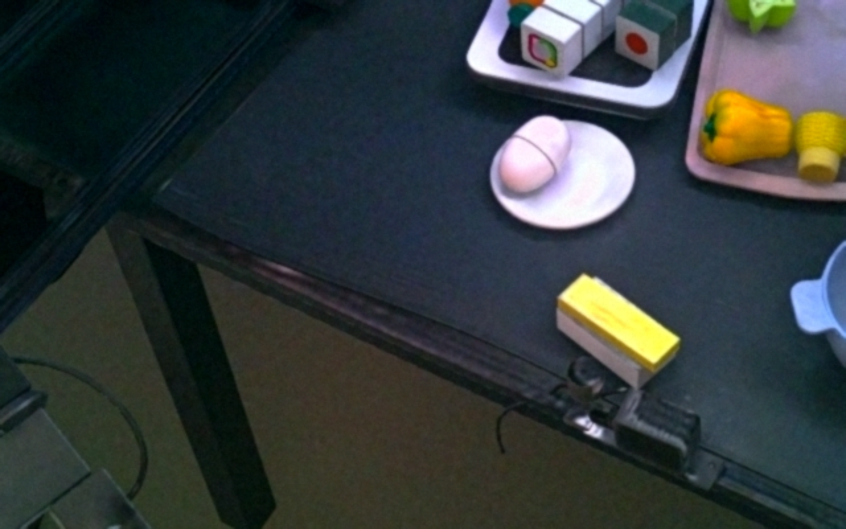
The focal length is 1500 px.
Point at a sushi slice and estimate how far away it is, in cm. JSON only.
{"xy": [651, 24], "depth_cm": 103.8}
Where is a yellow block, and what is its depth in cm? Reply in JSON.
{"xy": [652, 348], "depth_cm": 92.0}
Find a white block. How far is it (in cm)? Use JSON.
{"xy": [602, 352], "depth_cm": 94.5}
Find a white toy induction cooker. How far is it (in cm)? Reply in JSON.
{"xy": [500, 52], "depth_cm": 108.7}
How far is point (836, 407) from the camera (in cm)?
92.0
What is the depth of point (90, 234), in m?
1.053
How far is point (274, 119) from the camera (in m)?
1.112
